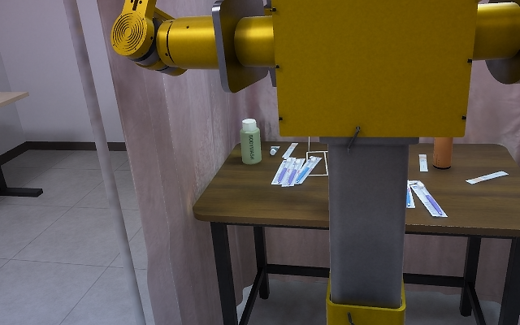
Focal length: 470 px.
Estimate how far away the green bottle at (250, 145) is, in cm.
177.7
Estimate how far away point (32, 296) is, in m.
2.259
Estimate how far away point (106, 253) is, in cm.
256.8
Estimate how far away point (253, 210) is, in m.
1.366
